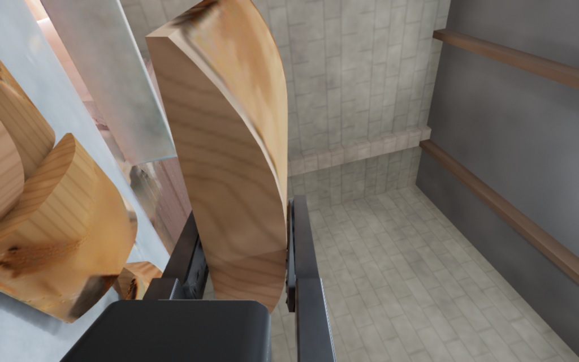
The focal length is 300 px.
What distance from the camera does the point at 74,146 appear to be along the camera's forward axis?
0.235 metres

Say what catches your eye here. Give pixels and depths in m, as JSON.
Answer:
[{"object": "wooden block", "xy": [230, 59], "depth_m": 0.081}]

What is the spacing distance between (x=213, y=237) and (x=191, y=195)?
0.018 meters

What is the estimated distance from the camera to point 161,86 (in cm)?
6.5

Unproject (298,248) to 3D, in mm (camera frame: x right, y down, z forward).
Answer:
(3, 22, 98)

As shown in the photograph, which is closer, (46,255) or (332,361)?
(332,361)

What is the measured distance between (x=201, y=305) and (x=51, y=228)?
0.725 feet

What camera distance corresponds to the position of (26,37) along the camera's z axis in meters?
0.294

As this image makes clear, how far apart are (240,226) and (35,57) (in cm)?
34.5

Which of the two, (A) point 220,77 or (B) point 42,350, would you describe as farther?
(B) point 42,350

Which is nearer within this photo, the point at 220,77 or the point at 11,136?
the point at 220,77

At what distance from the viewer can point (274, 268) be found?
0.105 meters

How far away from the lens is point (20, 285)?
19.8 cm

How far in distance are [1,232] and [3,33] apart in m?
0.195

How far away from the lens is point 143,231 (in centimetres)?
46.7

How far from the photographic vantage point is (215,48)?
0.076 metres

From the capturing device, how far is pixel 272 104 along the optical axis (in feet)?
0.345

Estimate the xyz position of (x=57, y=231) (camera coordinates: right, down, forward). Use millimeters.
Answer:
(-161, 35, 208)
